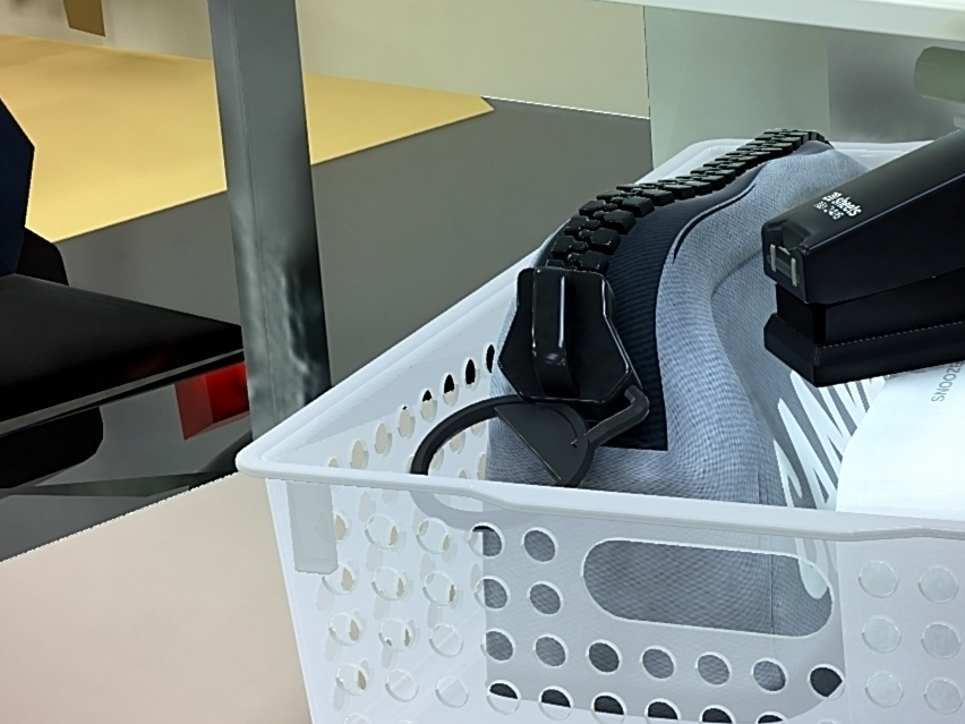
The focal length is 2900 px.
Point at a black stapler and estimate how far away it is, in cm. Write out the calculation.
Position in the image: (842, 279)
Opposite edges: (910, 152), (949, 363)
Size in the image = sqrt((949 - 910)^2 + (363 - 152)^2) = 215 px
Physical size ≈ 4.9 cm
Distance = focal length * physical size / size in the image = 2900 * 4.9 / 215 = 66.1 cm
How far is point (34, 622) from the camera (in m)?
0.739
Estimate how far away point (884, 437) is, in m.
0.606
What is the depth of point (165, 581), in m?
0.759
